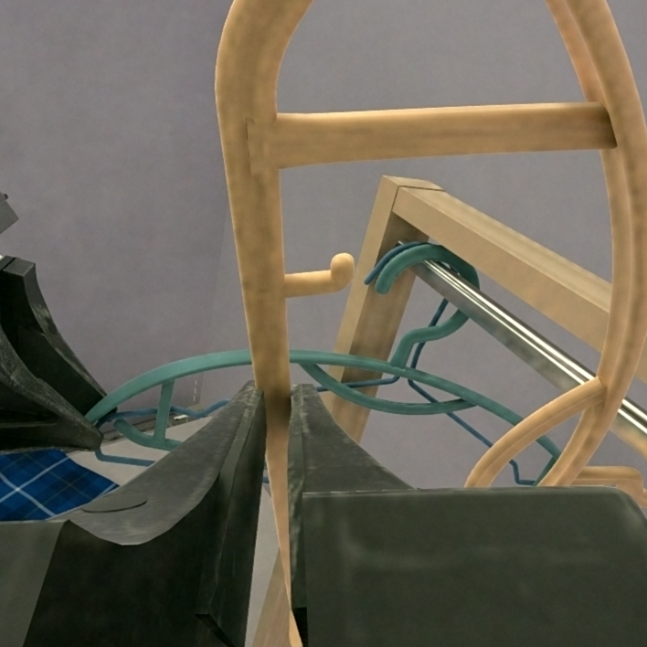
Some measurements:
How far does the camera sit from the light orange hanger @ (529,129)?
8.4 cm
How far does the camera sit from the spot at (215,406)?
36.6 cm
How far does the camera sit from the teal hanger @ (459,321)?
32.0 cm
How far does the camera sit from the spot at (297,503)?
7.9 cm
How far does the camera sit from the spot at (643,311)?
11.4 cm
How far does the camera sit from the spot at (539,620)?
2.7 cm
